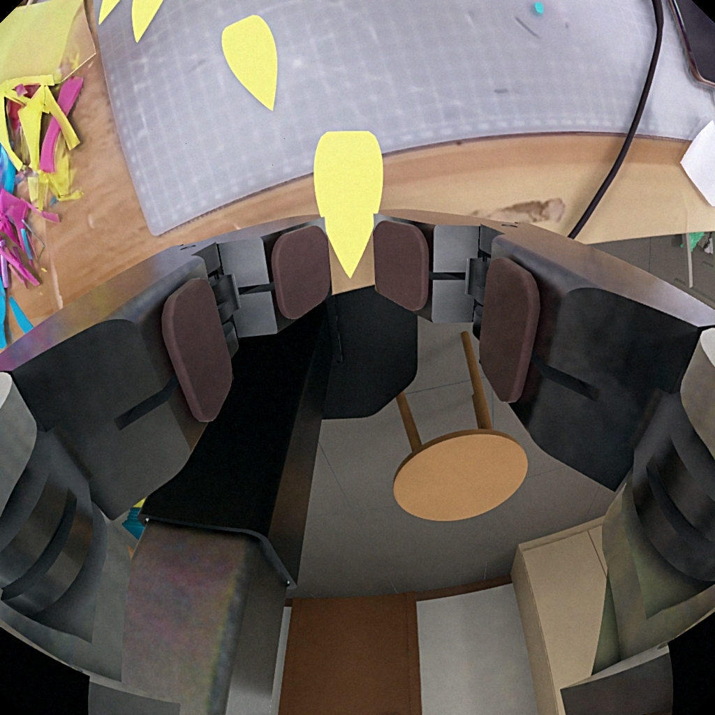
Measured from the camera, the pink offcut at x=16, y=209 is 140 mm away.
Measured from the camera, the pink strip at x=48, y=139 is 118 mm away.
Measured from the camera, the yellow petal at x=357, y=192 is 118 mm away.
